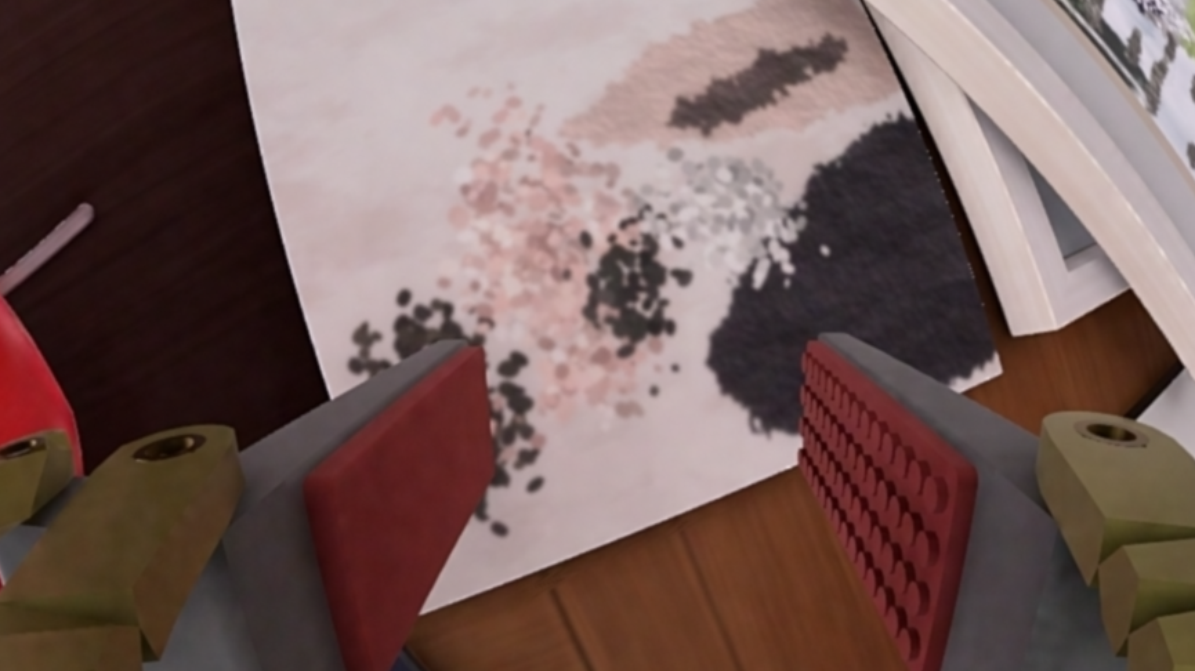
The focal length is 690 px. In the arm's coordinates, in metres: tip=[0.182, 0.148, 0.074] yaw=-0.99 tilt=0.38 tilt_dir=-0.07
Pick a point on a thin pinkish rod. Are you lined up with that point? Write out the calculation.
Thin pinkish rod: pixel (20, 271)
Going straight down, the gripper lands at: (578, 413)
Gap right in the image ≈ -0.219 m
Gap up in the image ≈ 0.062 m
Image right, in the arm's axes = (cos(yaw), sin(yaw)) = (cos(-0.99), sin(-0.99)) = (0.549, -0.836)
Image up, in the arm's axes = (-sin(yaw), cos(yaw)) = (0.836, 0.549)
Move = gap right · image right + gap up · image up = -0.219 · (0.549, -0.836) + 0.062 · (0.836, 0.549) = (-0.068, 0.217) m
New position = tip + move = (0.182, 0.148) + (-0.068, 0.217) = (0.114, 0.365) m
Distance to move = √((-0.068)² + 0.217²) = 0.227 m
Lined up (within 0.02 m)? 0.227 ≥ 0.02, so no
